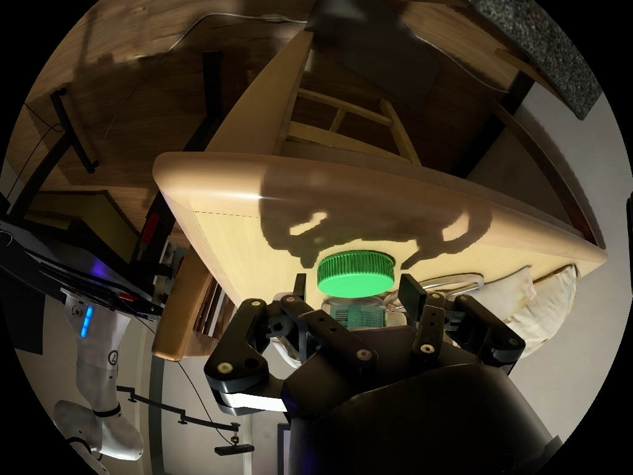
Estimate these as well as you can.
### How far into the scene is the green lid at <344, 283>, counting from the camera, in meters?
0.156 m

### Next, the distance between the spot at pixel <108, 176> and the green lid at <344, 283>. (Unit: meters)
1.752 m

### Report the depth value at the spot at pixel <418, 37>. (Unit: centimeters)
47.8 cm

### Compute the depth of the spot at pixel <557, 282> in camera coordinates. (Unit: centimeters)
19.5 cm

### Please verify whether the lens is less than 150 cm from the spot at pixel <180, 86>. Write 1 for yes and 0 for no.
1

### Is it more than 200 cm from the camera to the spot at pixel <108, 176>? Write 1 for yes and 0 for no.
0

